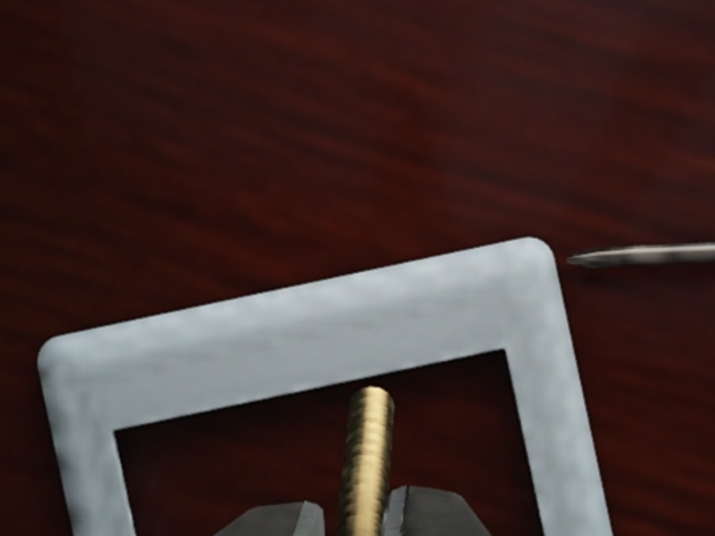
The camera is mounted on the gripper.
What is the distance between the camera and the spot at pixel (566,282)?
About 23.7 centimeters.

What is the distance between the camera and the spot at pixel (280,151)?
About 23.9 centimeters.

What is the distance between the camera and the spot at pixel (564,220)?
About 23.7 centimeters.

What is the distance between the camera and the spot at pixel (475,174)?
About 23.8 centimeters.

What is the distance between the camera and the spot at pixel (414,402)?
About 23.8 centimeters.

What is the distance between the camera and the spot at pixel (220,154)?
About 24.0 centimeters.

